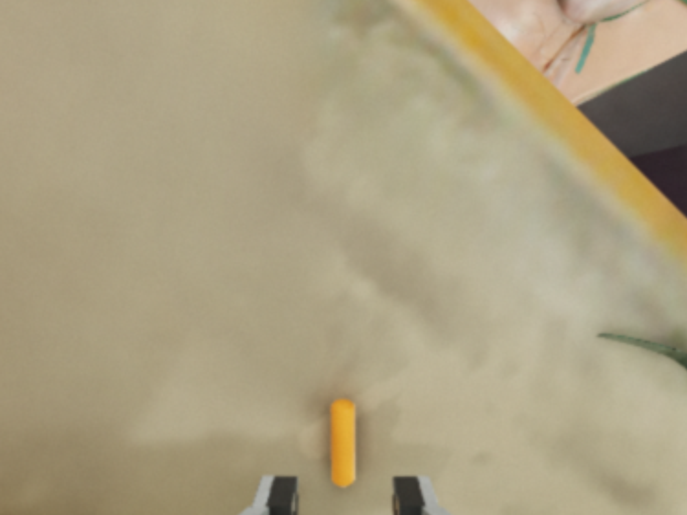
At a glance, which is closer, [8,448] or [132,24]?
[132,24]

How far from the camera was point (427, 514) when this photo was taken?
117 mm

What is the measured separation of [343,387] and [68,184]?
17.8 centimetres

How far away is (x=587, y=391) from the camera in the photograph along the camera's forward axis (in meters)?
0.185

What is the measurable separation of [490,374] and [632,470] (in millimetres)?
103

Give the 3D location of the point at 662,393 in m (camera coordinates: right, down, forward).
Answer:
(0.179, 0.076, 0.185)

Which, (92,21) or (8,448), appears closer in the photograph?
(92,21)

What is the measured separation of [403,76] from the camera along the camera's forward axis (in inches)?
6.60

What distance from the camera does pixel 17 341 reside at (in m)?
0.180

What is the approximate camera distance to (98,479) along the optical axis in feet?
0.617

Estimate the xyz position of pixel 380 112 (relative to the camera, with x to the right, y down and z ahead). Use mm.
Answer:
(19, -74, 169)

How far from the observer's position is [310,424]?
186 millimetres

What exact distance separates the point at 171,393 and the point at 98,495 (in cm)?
7.5

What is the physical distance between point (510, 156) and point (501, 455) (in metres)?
0.165

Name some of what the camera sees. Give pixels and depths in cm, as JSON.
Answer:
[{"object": "small orange cylinder", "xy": [345, 475], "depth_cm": 17.5}]

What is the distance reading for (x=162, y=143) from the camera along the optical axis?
170 mm

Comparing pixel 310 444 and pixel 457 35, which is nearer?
pixel 457 35

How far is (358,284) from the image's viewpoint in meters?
0.178
